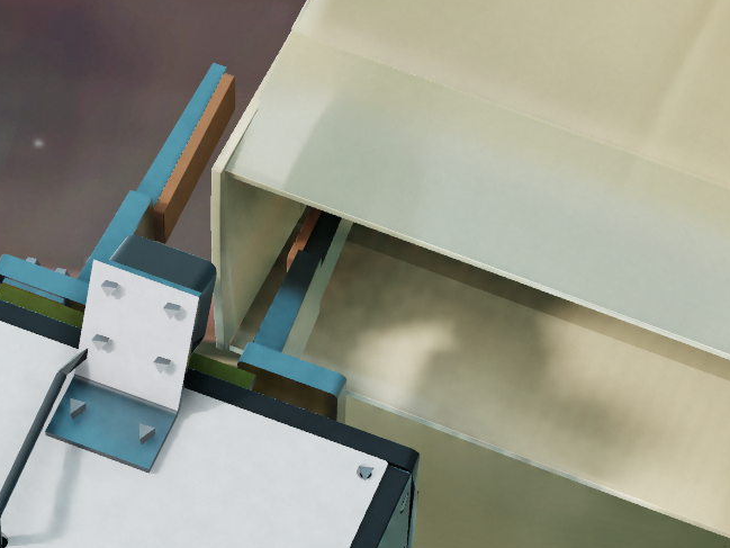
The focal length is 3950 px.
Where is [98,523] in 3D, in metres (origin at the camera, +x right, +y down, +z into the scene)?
(-0.063, 0.059, 0.929)

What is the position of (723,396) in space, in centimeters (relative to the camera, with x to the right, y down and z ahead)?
(9.3, 3.2, 102.4)

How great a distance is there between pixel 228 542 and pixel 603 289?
0.355ft

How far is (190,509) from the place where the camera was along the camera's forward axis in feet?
3.058

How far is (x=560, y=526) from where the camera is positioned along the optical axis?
3.735 feet

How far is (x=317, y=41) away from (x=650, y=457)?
0.140 metres

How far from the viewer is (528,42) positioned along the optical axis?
97.8 cm

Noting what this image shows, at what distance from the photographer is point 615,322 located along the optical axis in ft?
3.397

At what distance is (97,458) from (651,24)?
0.177 metres

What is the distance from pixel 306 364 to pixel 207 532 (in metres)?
0.054

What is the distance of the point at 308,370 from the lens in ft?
3.139

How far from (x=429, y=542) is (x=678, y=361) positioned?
15.2 cm

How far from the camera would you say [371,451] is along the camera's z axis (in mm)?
942

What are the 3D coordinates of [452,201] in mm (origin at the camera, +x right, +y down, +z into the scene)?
(21, -17, 955)

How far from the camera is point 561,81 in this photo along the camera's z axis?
972 millimetres

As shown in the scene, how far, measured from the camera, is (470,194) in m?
0.956

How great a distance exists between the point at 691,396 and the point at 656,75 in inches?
3.78

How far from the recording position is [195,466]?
0.938 metres
